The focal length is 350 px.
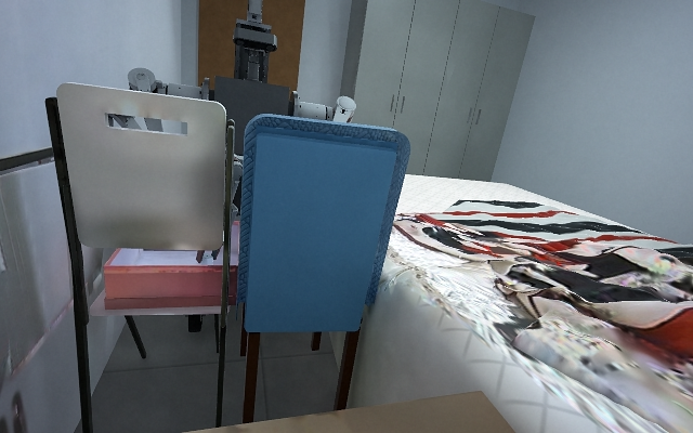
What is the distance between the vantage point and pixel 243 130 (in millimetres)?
1331

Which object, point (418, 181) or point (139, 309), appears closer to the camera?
point (139, 309)

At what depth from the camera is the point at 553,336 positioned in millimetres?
600

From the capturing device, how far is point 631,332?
653 mm

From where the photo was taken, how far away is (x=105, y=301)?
85.1cm

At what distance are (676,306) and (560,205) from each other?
1.555 metres

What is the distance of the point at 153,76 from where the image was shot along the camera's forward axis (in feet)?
3.988

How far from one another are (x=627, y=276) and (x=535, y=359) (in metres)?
0.578

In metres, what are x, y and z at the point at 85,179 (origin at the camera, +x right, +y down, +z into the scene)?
(-0.538, -0.077, 0.717)

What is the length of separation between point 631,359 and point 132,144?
1002 mm

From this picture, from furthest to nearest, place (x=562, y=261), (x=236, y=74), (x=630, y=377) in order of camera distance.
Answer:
(x=236, y=74) > (x=562, y=261) > (x=630, y=377)

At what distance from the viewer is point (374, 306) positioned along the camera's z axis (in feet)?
3.179

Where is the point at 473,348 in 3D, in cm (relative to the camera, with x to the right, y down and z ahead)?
(23.0, 23.8, 63.1)

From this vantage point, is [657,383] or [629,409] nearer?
[629,409]

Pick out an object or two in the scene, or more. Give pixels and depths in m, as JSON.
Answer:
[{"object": "red black white patterned blanket", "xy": [595, 331], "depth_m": 0.634}, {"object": "folding chair", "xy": [121, 163], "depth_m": 0.721}]

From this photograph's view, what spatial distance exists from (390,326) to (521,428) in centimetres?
39.3

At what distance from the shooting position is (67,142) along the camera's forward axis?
26.90 inches

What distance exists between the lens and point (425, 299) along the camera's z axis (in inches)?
30.84
